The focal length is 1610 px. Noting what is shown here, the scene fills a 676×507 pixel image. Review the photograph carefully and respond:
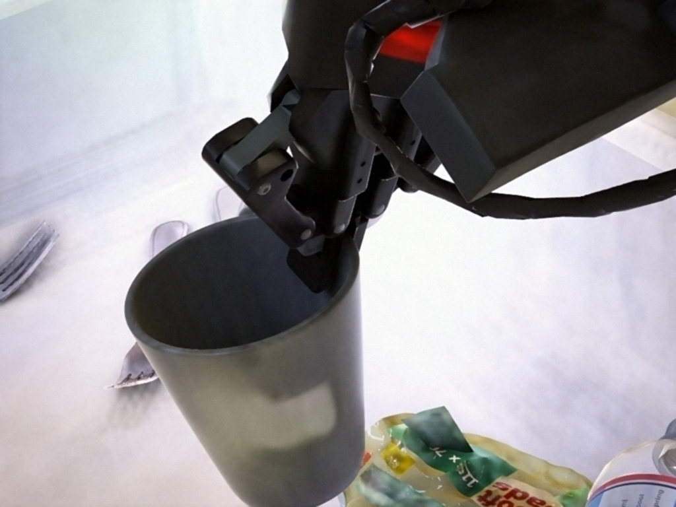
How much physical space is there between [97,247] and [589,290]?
1.293ft

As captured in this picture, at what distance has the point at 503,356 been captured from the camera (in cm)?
82.8

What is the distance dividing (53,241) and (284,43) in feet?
0.63

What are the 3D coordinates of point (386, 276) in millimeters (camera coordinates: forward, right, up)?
(924, 28, -13)

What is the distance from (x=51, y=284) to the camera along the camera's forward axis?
3.327 feet

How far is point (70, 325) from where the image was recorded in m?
0.97

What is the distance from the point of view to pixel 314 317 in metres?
0.59

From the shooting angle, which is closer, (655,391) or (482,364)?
(655,391)

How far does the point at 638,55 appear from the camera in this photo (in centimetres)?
49.7

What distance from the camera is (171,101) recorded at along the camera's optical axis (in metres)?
1.07

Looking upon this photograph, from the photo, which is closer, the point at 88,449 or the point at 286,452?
the point at 286,452

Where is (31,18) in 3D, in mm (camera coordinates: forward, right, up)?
(1030, -197, 151)

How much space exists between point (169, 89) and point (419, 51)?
1.853 ft

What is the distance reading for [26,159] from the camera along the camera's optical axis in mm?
1040

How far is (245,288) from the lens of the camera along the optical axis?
0.67 m

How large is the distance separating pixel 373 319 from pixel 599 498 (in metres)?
0.28

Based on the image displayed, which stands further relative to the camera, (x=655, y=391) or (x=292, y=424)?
(x=655, y=391)
